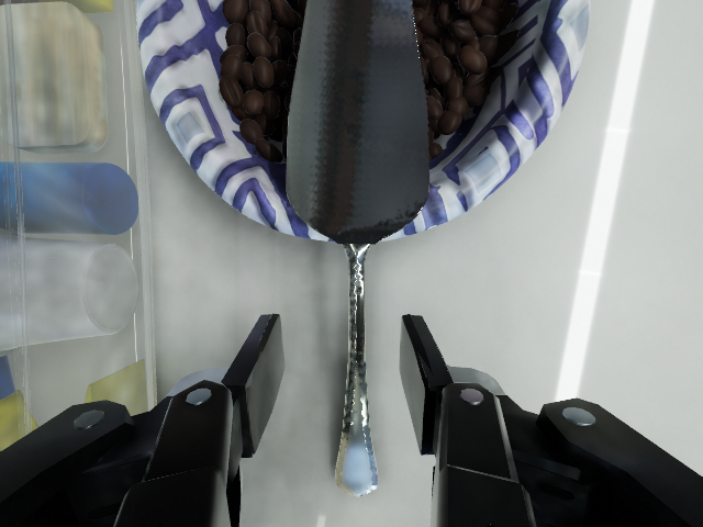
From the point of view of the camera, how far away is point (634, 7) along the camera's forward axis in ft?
0.444

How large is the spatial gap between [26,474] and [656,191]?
0.674ft

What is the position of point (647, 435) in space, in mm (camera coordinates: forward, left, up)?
(142, -125, -73)

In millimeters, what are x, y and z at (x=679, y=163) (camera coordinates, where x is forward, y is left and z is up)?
(136, -134, 41)

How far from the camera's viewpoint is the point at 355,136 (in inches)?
4.17

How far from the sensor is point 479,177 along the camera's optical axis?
10.7cm

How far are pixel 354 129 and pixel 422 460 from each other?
5.60 inches

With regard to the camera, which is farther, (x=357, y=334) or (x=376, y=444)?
(x=376, y=444)

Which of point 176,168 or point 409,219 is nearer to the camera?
point 409,219

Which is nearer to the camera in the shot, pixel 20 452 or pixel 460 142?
pixel 20 452

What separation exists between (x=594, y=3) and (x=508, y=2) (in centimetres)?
4.6

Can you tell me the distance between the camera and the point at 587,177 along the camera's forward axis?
0.458ft

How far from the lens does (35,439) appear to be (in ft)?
0.193

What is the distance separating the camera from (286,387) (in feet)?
0.509

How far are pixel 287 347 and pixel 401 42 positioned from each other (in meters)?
0.127

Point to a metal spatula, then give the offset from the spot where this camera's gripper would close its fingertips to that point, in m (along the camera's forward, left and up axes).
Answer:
[334, 100], offset (-0.012, 0.002, 0.078)

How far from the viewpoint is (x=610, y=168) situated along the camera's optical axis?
0.455ft

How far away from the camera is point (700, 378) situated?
0.139 m
